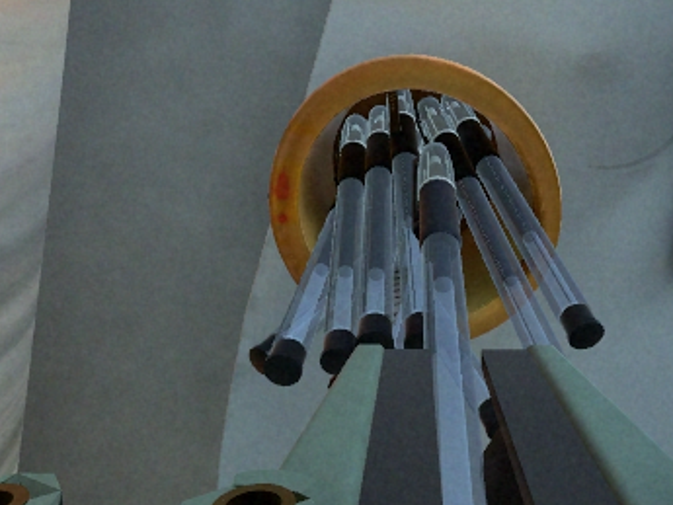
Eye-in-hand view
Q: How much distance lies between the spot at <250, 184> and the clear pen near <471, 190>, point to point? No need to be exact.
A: distance from the spot at <250, 184> to the clear pen near <471, 190> is roughly 62 centimetres
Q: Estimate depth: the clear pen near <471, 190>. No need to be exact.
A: The scene depth at the clear pen near <471, 190> is 21 centimetres.
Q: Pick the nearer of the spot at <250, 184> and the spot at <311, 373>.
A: The spot at <250, 184> and the spot at <311, 373> differ in depth, and the closer of them is the spot at <311, 373>.
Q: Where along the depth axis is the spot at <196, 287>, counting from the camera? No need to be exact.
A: Along the camera's viewing axis, the spot at <196, 287> is 86 centimetres out.
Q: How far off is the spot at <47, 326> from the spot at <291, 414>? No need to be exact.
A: The vector from the spot at <291, 414> to the spot at <47, 326> has a length of 65 centimetres.
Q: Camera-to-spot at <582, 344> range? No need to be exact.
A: The z-distance from the camera to the spot at <582, 344> is 15 centimetres.
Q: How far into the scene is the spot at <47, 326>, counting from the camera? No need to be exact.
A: The scene depth at the spot at <47, 326> is 90 centimetres.
